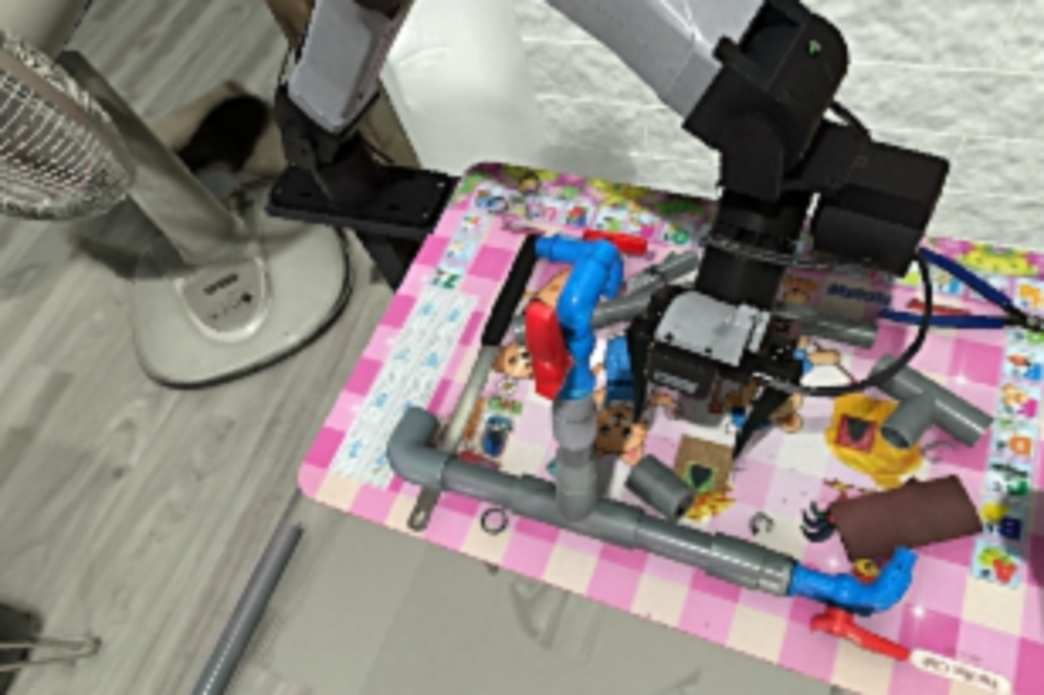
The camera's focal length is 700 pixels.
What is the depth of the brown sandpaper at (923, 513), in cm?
49.7
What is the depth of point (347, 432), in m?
0.621
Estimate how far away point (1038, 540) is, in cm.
48.9
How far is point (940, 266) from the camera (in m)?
0.595
